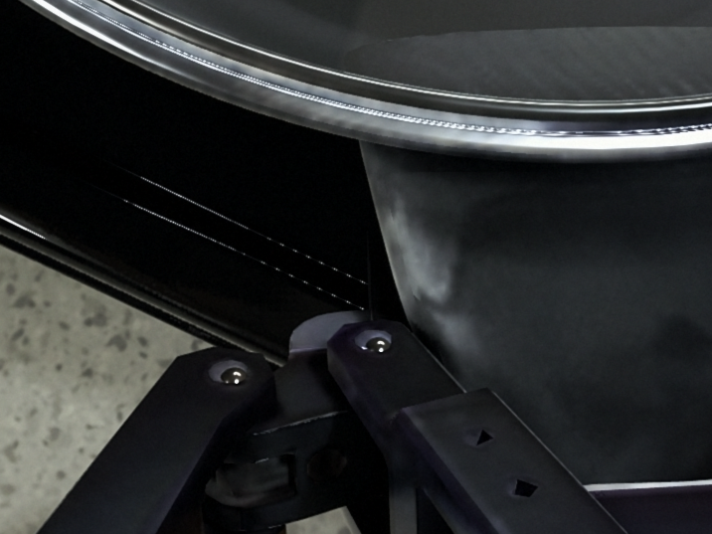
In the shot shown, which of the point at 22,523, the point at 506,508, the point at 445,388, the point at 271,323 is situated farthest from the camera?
the point at 22,523

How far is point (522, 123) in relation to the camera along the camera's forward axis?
0.398ft

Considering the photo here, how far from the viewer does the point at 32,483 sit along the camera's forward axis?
0.248 meters

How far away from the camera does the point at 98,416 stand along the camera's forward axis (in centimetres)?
25.0

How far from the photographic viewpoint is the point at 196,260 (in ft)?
0.645

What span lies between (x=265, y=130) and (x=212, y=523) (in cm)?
10.4

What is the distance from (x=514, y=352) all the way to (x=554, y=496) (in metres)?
0.036

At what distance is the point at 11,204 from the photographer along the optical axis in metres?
0.199

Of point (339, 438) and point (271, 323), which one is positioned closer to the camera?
point (339, 438)

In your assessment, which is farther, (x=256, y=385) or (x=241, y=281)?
(x=241, y=281)

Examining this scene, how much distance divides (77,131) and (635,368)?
0.138 m

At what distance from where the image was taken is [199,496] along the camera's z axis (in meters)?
0.104

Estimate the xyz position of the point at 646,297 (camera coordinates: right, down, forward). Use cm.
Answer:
(3.7, 0.4, 12.3)

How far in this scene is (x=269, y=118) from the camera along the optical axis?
21.1 cm

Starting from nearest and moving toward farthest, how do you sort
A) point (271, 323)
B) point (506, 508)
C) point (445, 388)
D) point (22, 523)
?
point (506, 508), point (445, 388), point (271, 323), point (22, 523)

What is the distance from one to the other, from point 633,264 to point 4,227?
0.436 ft

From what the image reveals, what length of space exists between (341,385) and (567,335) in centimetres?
2.9

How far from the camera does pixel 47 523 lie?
0.309 ft

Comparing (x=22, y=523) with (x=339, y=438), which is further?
(x=22, y=523)

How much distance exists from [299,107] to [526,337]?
4.1 cm

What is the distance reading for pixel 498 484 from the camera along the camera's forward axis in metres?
0.090

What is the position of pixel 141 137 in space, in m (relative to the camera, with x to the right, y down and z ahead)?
(-0.046, -0.028, 0.210)

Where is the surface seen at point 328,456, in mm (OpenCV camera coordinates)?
(-4, 25, 128)
